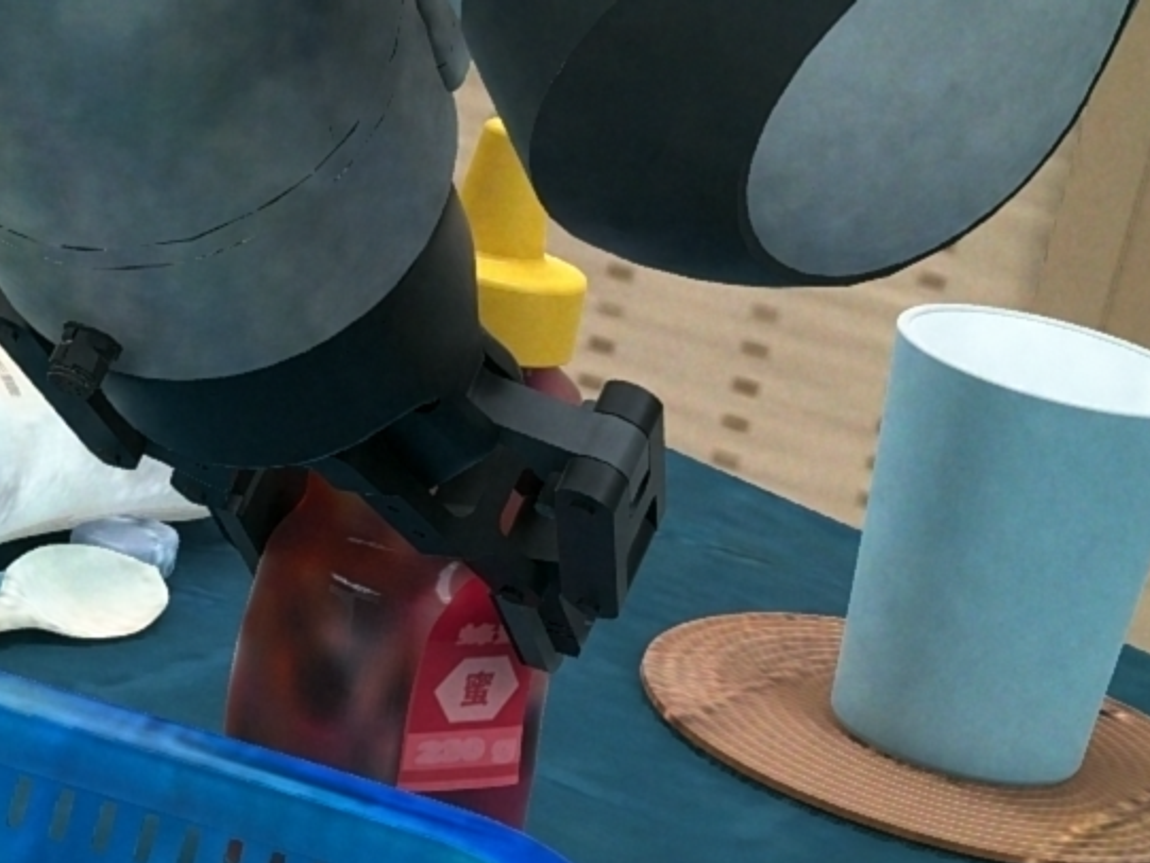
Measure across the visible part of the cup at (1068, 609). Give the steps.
Real size ≈ 11.8 cm
Edge pixels: (1037, 786), (1116, 338)
Size in pixels = √((1116 - 1037)² + (786 - 338)²) = 455 px
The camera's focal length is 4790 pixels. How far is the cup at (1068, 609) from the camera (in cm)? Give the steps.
Depth = focal length · real size / size in pixels = 4790 · 11.8 / 455 = 124.2 cm
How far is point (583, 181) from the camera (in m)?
0.70
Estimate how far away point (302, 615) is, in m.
0.97
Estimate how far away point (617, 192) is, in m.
0.70
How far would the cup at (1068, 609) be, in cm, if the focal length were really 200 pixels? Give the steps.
Depth = focal length · real size / size in pixels = 200 · 11.8 / 455 = 5.2 cm
